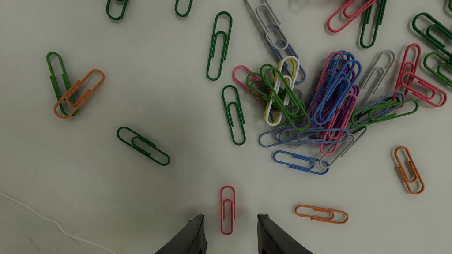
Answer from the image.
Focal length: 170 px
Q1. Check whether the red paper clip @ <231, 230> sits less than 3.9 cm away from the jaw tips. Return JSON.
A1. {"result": true}

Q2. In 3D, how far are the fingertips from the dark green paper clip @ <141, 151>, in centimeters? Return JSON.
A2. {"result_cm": 5.9}

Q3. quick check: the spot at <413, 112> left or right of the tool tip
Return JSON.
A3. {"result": "right"}

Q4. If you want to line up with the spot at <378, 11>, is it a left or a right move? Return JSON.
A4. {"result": "right"}

